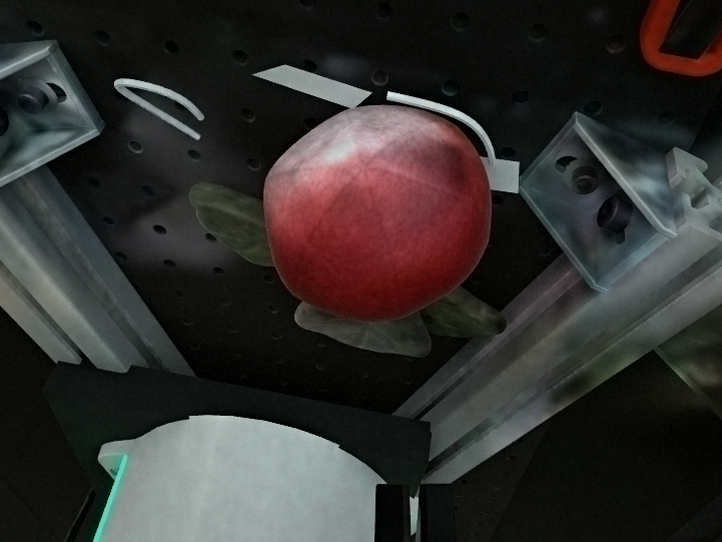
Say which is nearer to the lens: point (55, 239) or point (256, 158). Point (256, 158).
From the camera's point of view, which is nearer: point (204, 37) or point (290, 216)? Point (290, 216).
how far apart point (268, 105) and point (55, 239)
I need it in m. 0.134 m.
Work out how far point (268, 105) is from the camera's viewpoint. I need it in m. 0.260 m.
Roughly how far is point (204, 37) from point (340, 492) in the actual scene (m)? 0.221 m.
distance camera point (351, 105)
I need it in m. 0.210 m.
